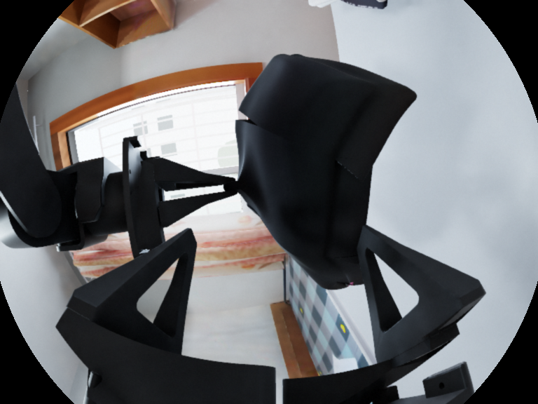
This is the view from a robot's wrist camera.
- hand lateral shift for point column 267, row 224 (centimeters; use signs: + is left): +0.5
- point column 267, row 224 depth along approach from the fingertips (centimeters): 4.2
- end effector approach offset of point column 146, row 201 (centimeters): 2.7
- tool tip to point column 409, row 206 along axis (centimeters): 9.3
